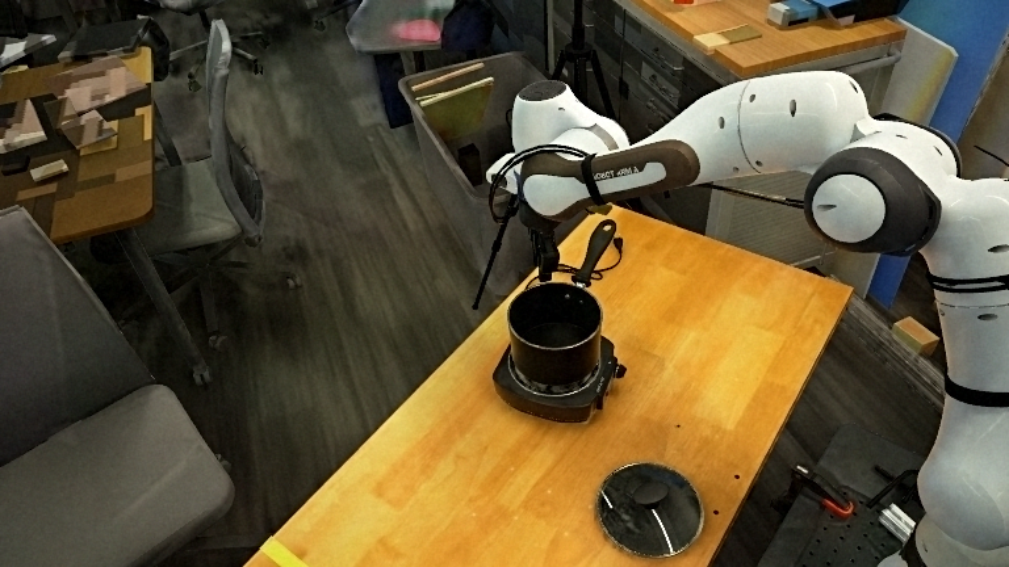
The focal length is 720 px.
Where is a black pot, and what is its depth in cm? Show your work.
Pixel: (547, 328)
Opposite edges: (517, 294), (600, 305)
Size in pixels = sqrt((600 - 517)^2 + (305 - 294)^2) = 84 px
Real size: about 14.7 cm
Depth = focal length * real size / size in pixels = 720 * 14.7 / 84 = 126.0 cm
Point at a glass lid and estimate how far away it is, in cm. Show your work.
Pixel: (647, 500)
Opposite edges: (596, 510), (702, 510)
Size in pixels = 702 - 596 = 106 px
Real size: about 16.7 cm
Depth = focal length * real size / size in pixels = 720 * 16.7 / 106 = 113.4 cm
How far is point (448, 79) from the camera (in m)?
2.965
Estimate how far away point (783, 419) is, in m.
1.264
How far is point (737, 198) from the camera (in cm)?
210.2
